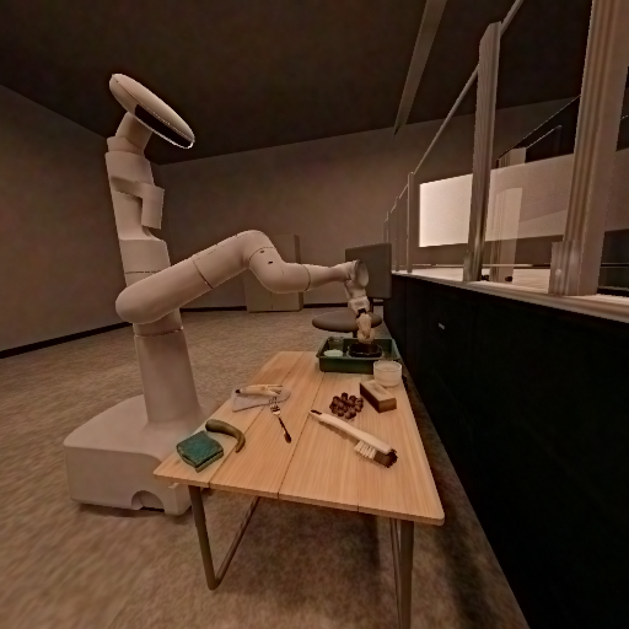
Estimate, in the real 3D scene, the distance from the dark purple grapes at 340,412 to the spot at pixel 378,283.
Roughly 119.4 centimeters.
Please report the distance between the lens and the off-white cup at 382,372.
Estimated at 81.9 centimeters.
How far from the teal sponge at 203,449 is the grey blue cloth at 247,403?
Just about 21.5 centimeters.
